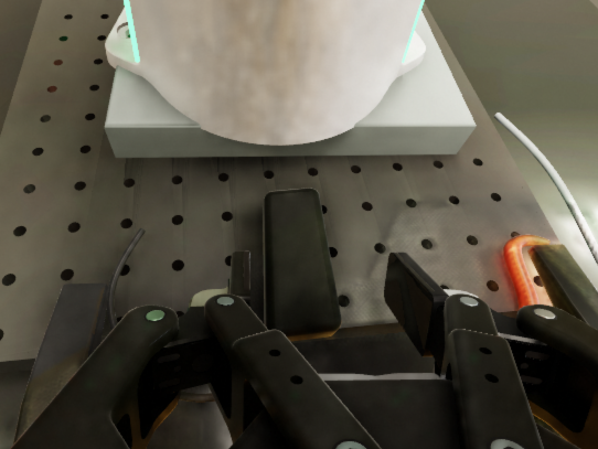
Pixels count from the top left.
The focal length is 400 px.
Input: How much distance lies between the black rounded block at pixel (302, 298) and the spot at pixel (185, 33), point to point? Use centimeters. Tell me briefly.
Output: Approximately 12.6 cm.
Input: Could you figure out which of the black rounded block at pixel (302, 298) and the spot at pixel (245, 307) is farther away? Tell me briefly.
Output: The black rounded block at pixel (302, 298).
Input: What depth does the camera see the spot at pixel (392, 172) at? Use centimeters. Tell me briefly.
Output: Its depth is about 23.3 cm.
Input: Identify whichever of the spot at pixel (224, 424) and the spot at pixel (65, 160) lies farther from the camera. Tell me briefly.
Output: The spot at pixel (65, 160), it's more distant.
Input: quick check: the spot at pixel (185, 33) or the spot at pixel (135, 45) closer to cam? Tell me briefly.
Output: Looks like the spot at pixel (185, 33).
